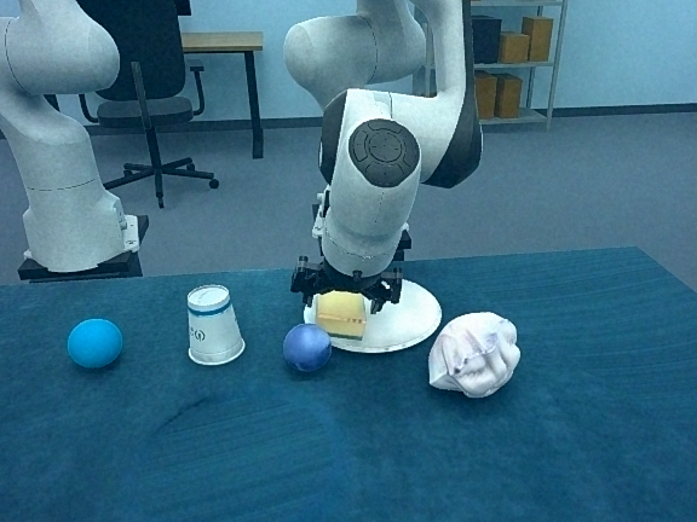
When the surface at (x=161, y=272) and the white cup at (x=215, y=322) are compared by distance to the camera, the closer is the white cup at (x=215, y=322).
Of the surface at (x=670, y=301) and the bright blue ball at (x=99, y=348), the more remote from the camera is the surface at (x=670, y=301).
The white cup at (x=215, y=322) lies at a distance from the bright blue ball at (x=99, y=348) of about six inches.
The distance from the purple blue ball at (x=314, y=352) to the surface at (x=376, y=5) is twenty-one inches.
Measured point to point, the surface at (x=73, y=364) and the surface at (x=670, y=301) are thirty-five inches apart.
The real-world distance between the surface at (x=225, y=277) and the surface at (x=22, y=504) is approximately eighteen inches.
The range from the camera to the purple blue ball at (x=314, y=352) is twenty-eight inches.
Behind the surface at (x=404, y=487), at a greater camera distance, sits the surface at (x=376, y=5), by eleven inches.
